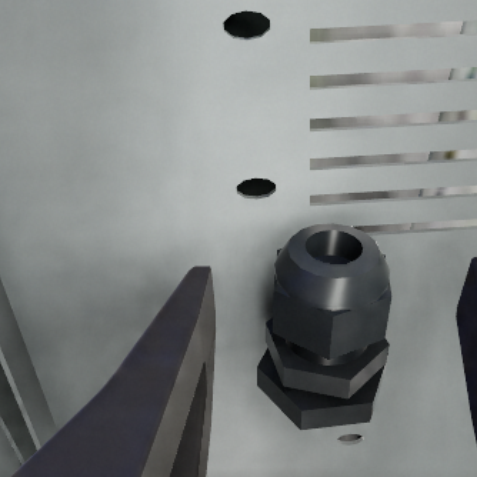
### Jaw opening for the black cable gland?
19 millimetres

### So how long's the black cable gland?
34 millimetres

